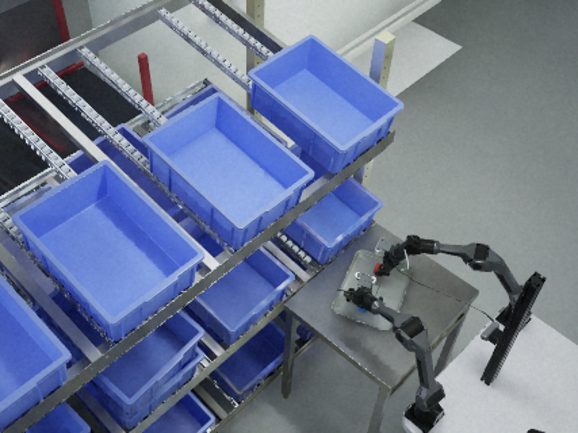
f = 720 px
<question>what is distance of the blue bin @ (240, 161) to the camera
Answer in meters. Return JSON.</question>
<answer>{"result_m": 2.62}</answer>
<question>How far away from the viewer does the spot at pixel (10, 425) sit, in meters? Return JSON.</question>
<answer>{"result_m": 2.00}</answer>
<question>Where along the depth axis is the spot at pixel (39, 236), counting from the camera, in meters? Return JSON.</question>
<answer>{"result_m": 2.30}</answer>
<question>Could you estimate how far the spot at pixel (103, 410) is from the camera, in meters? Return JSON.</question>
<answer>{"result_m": 2.56}</answer>
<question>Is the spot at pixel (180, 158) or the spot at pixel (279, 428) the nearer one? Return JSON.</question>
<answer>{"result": "spot at pixel (180, 158)"}</answer>
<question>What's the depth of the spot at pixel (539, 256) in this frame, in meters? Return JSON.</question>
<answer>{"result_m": 4.13}</answer>
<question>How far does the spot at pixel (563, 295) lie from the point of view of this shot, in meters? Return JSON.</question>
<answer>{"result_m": 3.95}</answer>
